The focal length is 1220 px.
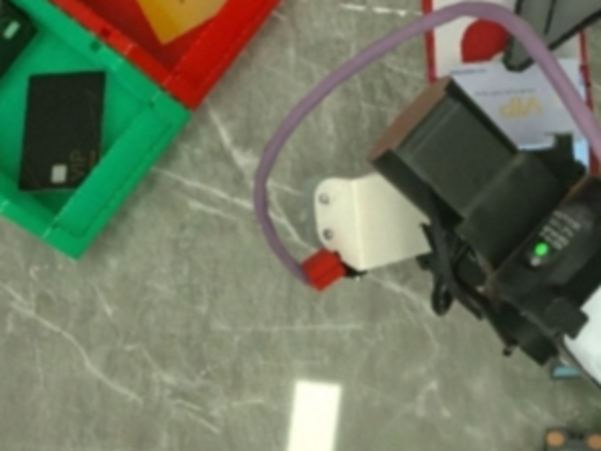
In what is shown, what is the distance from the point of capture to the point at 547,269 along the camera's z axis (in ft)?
1.662

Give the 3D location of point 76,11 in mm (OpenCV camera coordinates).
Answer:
(-138, -132, 767)

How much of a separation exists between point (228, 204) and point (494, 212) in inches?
11.60

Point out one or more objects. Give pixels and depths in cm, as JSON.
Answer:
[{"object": "green storage bin", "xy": [145, 139], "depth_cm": 79.2}]

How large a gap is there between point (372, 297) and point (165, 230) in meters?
0.145

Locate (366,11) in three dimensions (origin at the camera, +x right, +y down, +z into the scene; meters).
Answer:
(0.045, -0.144, 0.820)

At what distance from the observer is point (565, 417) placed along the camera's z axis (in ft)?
2.492

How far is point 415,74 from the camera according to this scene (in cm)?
80.8

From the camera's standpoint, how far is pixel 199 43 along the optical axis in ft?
2.580

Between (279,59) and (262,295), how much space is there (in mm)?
159

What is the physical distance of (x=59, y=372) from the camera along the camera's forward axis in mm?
819

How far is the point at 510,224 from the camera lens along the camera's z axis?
0.556 m

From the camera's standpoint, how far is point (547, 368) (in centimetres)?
76.6

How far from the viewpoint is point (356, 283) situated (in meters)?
0.794
